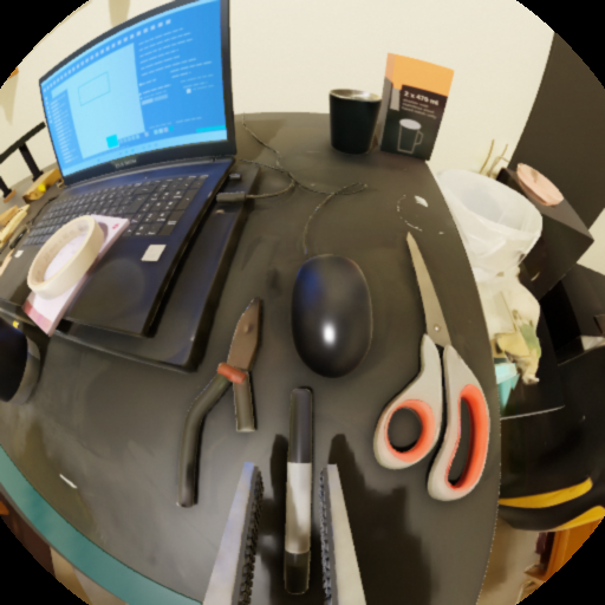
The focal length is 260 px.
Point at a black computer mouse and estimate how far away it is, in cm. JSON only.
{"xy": [334, 285], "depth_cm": 16.7}
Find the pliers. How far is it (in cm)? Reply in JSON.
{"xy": [247, 351], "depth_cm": 16.8}
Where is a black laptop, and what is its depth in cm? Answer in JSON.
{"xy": [142, 114], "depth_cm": 22.1}
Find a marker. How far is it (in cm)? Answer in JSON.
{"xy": [303, 496], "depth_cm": 11.5}
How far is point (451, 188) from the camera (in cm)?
37.9
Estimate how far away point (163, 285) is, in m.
0.17
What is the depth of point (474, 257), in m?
0.32
